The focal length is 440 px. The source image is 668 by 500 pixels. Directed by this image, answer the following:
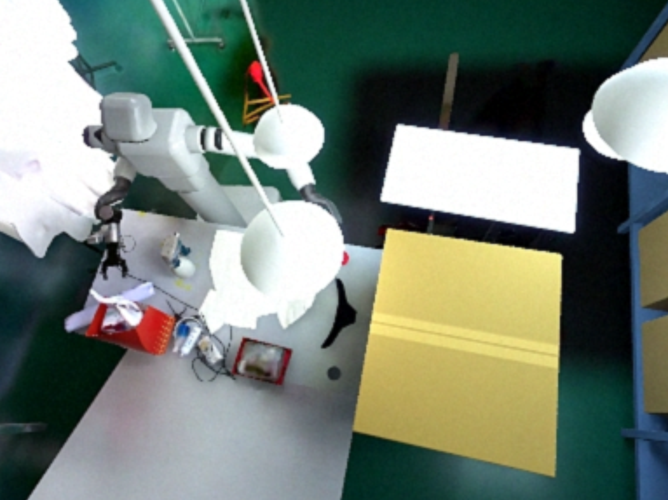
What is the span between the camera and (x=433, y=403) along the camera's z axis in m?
1.166

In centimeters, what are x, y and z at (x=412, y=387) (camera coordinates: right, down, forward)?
(20.8, 36.5, 118.4)

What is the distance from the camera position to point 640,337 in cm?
223.7

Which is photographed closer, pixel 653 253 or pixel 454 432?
pixel 454 432

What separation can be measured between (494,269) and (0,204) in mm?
1883

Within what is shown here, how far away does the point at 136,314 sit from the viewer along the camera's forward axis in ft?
5.539

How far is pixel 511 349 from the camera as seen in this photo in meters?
1.193

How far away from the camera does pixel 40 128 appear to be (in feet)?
6.234

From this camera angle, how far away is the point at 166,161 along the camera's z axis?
1.610m

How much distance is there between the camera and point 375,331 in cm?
124.1

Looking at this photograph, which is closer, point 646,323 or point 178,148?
point 178,148

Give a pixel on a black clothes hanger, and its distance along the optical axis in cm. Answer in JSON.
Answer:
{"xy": [346, 309], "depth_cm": 186.3}

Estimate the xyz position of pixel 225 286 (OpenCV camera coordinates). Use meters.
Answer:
(-0.476, 0.161, 1.950)

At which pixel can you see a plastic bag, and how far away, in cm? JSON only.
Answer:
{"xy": [269, 364], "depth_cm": 176.1}

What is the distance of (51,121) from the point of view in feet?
6.171

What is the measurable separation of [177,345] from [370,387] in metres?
0.993

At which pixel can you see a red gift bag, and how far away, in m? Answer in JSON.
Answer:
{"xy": [156, 330], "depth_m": 1.777}

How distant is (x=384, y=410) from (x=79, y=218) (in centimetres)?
187.6

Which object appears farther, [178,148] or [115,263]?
[115,263]

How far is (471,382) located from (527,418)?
155mm
